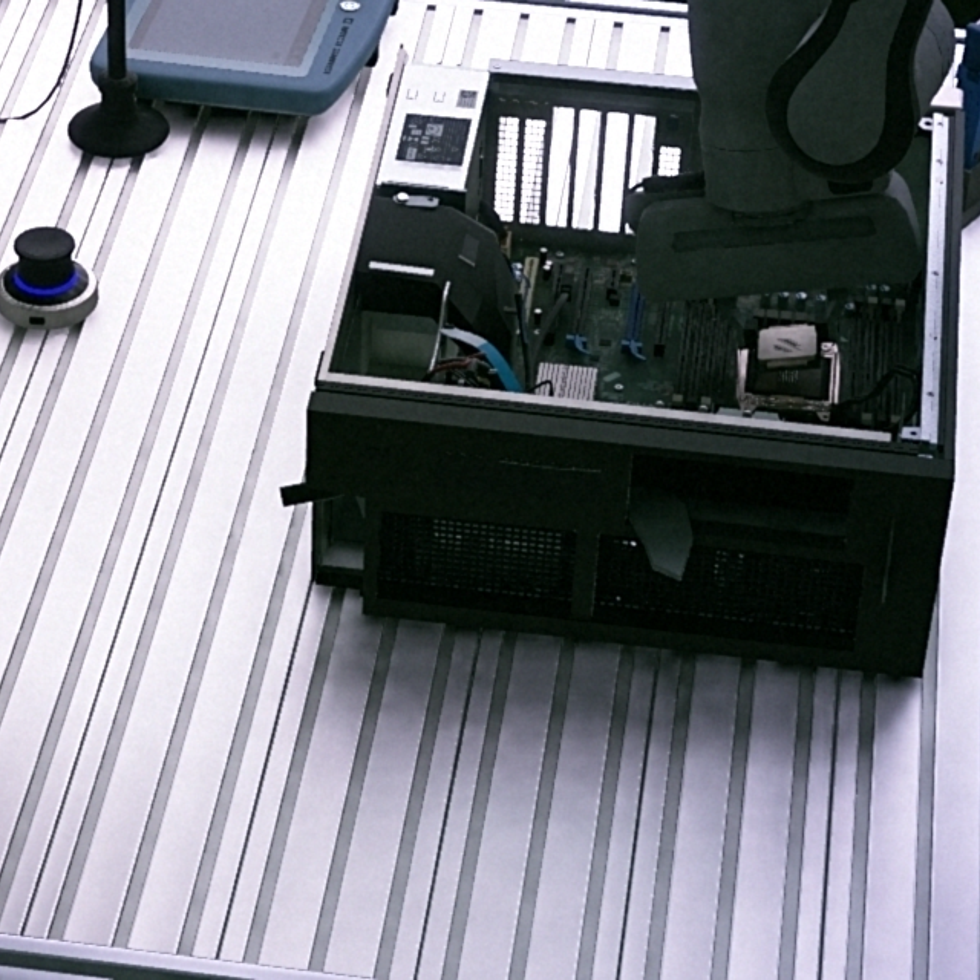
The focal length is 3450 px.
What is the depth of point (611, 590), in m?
2.29
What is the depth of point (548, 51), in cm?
289.0
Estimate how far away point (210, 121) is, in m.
2.79
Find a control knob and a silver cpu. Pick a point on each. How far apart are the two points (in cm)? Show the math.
Control knob: pixel (54, 288), depth ≈ 256.6 cm
Silver cpu: pixel (772, 346), depth ≈ 247.2 cm
Gap across the image ≈ 52.5 cm
Depth gap = 256.6 - 247.2 = 9.4 cm
Total distance = √(gap across the image² + depth gap²) = √(52.5² + 9.4²) = 53.3 cm
